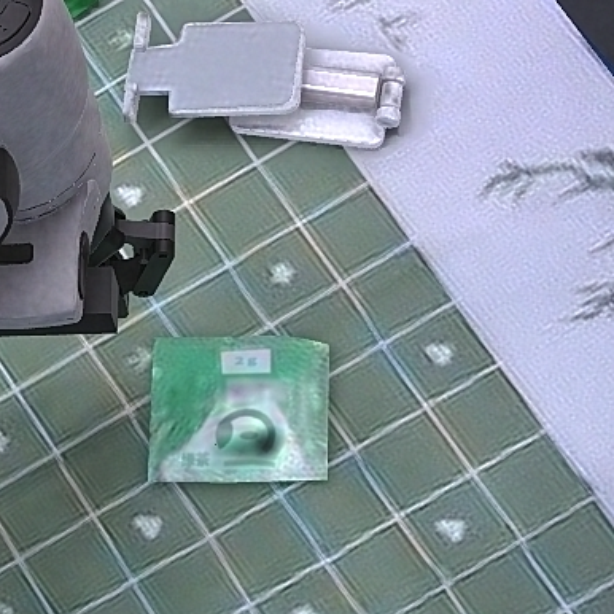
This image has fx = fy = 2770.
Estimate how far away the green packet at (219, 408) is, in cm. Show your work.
Real span ≈ 10.1 cm
Edge pixels: (151, 408), (327, 408)
Span in the image = 327 − 151 = 176 px
Depth = focal length × real span / span in the image = 2770 × 10.1 / 176 = 159.0 cm
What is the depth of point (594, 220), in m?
1.599
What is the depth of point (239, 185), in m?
1.642
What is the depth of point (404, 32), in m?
1.661
